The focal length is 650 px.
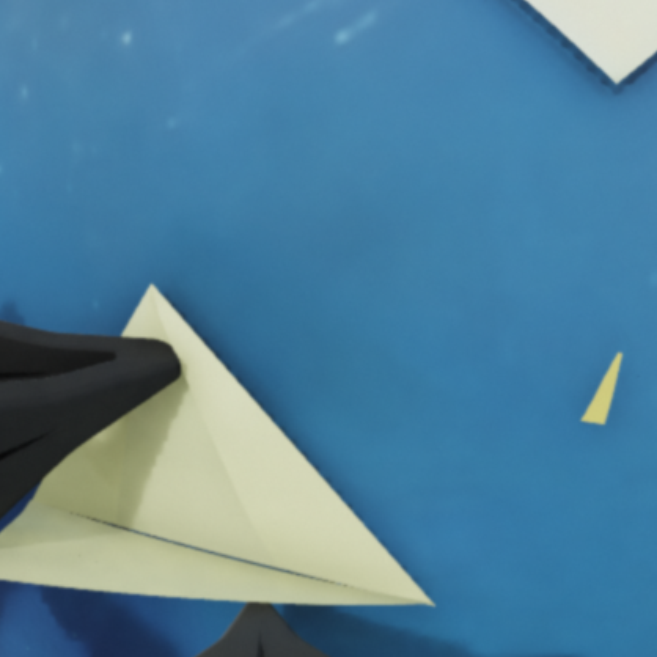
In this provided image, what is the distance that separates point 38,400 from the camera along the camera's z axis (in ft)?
0.427

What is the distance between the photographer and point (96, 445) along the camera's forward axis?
0.184 meters

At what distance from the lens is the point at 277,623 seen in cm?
11.6

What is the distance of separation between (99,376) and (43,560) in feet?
0.150

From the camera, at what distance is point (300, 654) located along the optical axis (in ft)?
0.316

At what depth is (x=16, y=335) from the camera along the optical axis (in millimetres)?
155

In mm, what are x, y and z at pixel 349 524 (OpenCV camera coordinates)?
(5, 45, 145)

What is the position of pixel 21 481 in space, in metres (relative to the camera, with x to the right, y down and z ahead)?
(-0.069, 0.034, 0.131)

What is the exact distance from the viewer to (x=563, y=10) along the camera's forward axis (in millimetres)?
108

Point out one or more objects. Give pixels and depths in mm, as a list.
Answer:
- yellow folded paper triangle [205, 475]: 165 mm

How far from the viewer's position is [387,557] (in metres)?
0.141

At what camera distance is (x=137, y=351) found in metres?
0.157
